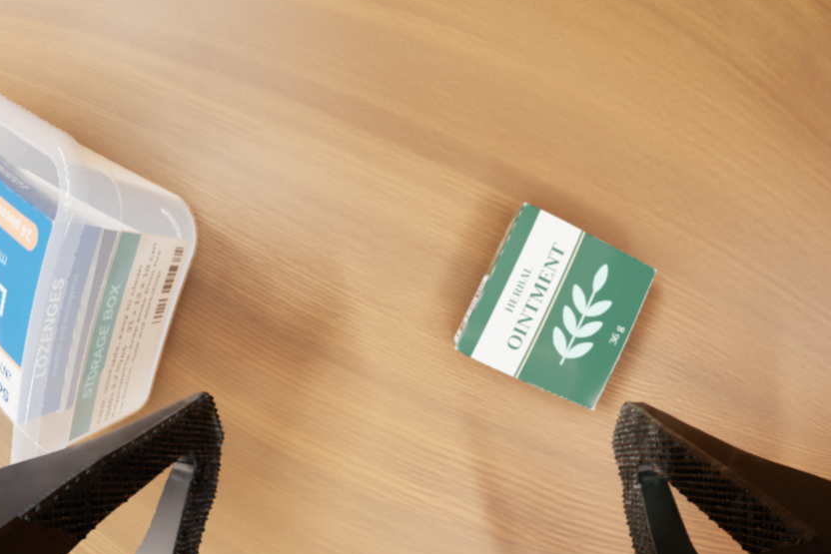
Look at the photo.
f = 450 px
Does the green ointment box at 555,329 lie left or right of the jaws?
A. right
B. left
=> A.
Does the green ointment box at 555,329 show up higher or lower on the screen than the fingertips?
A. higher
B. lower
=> A.
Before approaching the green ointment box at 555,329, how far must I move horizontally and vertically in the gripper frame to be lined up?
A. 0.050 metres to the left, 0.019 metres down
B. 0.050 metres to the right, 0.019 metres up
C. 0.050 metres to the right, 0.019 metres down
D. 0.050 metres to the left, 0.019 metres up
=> C.
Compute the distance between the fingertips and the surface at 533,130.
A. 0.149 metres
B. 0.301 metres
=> A.
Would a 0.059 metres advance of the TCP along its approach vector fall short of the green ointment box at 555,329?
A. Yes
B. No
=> A.
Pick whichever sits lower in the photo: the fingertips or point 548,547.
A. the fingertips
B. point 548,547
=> B.
